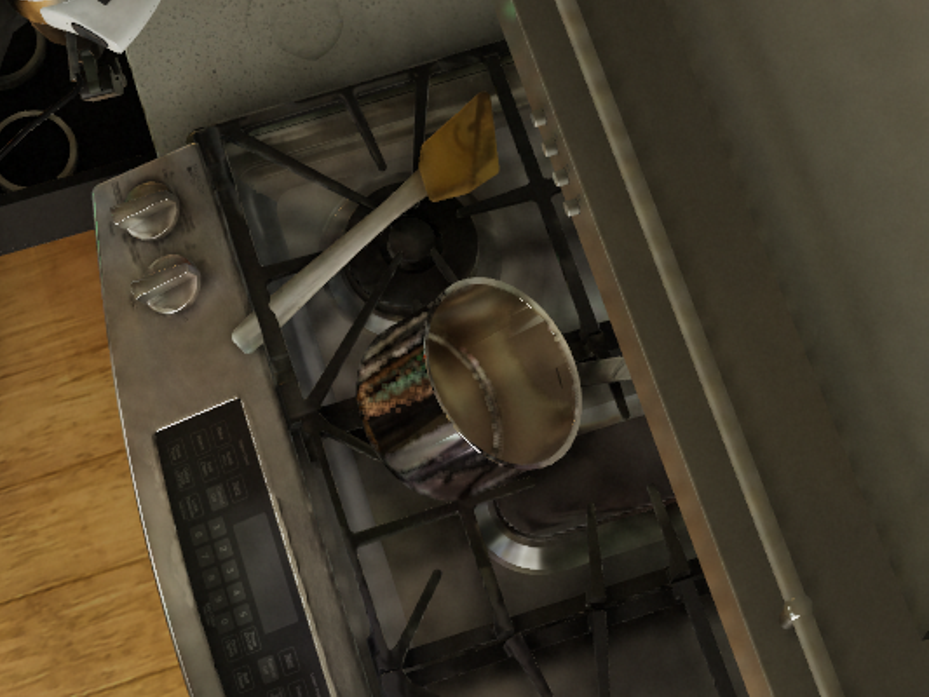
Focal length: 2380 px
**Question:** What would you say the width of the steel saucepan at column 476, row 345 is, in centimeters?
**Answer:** 17 cm

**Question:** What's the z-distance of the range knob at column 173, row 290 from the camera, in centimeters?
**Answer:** 202 cm

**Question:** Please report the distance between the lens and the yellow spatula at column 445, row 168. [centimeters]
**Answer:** 204 cm

